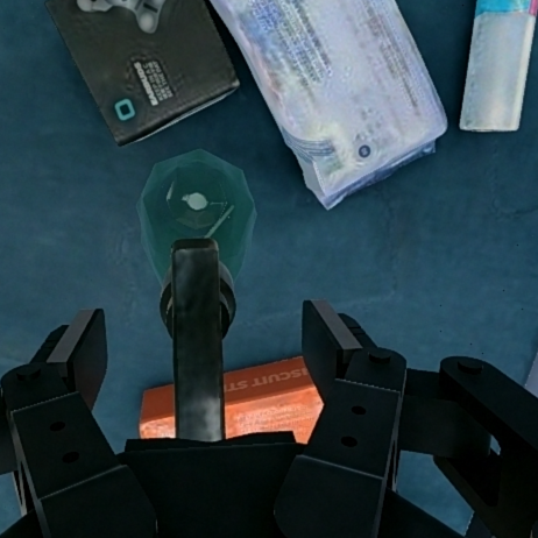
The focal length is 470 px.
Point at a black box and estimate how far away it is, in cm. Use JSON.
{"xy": [113, 29], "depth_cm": 32.5}
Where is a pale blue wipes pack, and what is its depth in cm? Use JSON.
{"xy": [346, 65], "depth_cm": 33.6}
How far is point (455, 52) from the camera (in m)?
0.418
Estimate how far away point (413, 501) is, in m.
0.516
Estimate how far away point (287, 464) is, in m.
0.079
